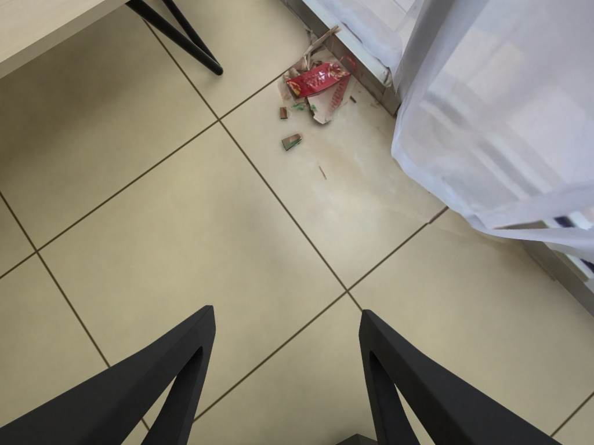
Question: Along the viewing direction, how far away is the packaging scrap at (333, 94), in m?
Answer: 0.511 m

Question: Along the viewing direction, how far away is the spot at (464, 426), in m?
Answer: 0.047 m

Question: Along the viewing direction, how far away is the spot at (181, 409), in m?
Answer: 0.081 m

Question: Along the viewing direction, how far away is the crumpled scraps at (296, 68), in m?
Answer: 0.513 m

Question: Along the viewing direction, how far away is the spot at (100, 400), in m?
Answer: 0.050 m

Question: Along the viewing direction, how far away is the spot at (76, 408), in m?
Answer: 0.048 m

